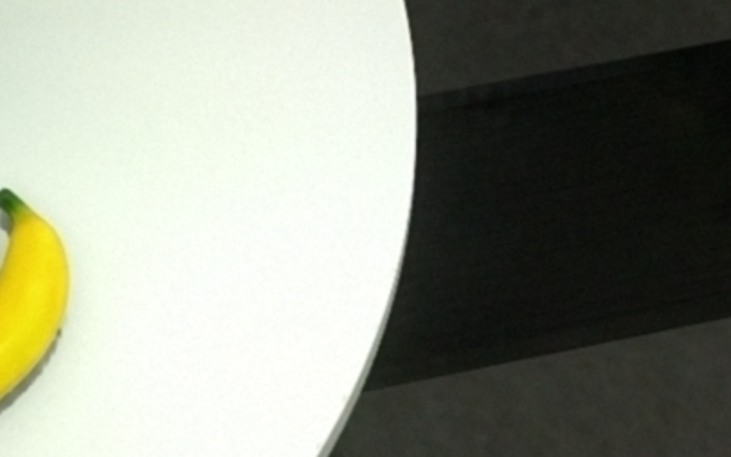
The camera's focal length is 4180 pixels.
The surface at 249,308 lies at roughly 1.9 m from the camera.
The yellow banana at 27,330 appears at a camera distance of 1.9 m.
The camera depth at the surface at 344,197 is 2.0 m.
